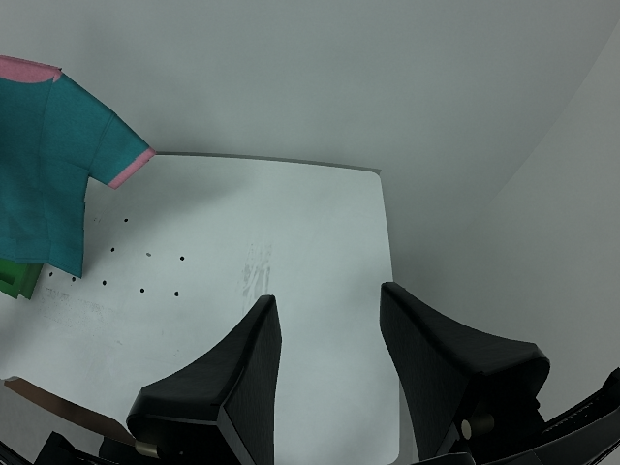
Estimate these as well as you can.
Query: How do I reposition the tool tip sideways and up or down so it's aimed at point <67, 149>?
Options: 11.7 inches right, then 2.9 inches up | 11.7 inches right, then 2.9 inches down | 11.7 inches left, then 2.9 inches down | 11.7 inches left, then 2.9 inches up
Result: 11.7 inches left, then 2.9 inches up
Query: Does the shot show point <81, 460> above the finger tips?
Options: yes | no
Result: no
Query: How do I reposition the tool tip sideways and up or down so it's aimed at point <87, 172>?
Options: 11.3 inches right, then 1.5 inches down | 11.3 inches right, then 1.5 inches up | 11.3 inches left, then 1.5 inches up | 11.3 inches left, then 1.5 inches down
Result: 11.3 inches left, then 1.5 inches up
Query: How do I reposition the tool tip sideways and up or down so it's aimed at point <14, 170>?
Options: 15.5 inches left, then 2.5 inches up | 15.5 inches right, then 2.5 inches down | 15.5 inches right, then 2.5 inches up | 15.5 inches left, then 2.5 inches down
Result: 15.5 inches left, then 2.5 inches up
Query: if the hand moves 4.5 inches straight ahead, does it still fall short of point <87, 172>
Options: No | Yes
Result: Yes
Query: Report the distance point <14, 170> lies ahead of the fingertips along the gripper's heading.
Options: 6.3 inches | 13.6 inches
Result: 6.3 inches
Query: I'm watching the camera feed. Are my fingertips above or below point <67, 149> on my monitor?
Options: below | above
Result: below
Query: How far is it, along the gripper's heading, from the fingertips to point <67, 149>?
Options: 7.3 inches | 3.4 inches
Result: 7.3 inches
